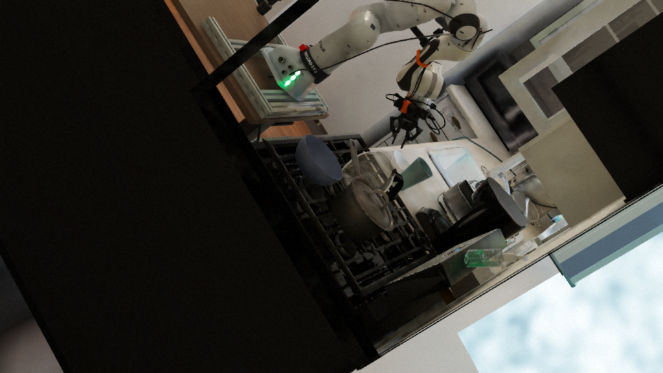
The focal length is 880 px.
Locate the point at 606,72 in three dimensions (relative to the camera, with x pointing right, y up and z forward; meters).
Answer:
(0.643, 0.266, 2.052)

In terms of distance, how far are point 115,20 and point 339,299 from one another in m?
1.061

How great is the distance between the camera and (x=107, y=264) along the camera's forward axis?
8.764 ft

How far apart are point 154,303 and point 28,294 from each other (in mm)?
492

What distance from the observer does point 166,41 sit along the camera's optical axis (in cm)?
252.9

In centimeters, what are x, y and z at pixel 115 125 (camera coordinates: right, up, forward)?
(-64.6, 18.3, 262.2)

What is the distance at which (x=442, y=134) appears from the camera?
5164 mm

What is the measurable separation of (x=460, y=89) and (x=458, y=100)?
0.159m

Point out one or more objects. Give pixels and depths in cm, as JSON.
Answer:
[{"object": "teal cup", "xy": [419, 168], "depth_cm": 325.4}, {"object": "steel saucepan", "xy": [358, 226], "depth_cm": 257.3}, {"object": "blue bowl", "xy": [306, 157], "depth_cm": 255.0}]

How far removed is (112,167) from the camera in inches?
103.85

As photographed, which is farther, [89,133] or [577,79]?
[89,133]

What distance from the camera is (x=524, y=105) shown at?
334.1cm

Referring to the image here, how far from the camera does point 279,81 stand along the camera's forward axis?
2.976 m

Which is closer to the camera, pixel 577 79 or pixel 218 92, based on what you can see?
pixel 577 79

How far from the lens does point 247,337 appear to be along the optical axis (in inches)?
98.07

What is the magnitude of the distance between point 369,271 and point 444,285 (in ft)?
1.002

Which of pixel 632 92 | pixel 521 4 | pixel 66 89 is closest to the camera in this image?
pixel 632 92

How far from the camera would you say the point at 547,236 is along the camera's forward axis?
3514 mm
